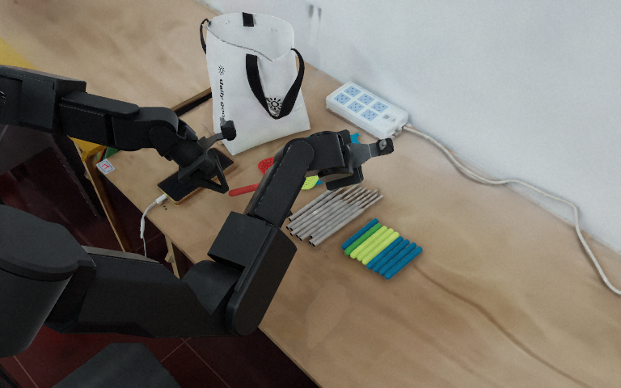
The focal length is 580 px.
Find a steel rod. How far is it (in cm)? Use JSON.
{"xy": [339, 208], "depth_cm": 124.3}
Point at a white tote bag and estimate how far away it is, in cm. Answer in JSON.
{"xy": [251, 64], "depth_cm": 117.2}
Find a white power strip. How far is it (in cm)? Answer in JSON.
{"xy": [360, 106], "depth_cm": 143.1}
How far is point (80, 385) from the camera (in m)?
1.533
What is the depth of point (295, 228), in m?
1.210
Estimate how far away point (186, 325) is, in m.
0.777
